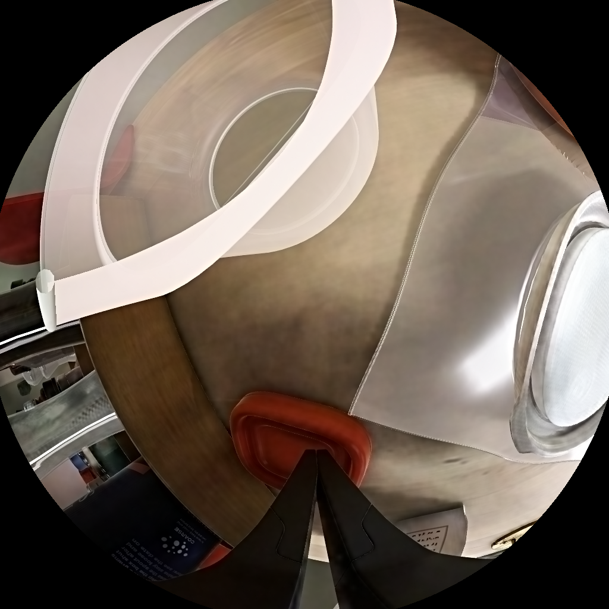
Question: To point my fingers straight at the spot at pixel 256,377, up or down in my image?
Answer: up

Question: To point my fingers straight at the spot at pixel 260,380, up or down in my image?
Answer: up

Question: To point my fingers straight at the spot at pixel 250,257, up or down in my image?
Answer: up

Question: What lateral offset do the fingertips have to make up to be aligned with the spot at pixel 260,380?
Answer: 2.4 cm left

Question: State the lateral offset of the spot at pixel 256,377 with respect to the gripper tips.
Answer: 2.5 cm left

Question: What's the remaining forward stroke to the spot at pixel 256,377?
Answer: 2.2 cm

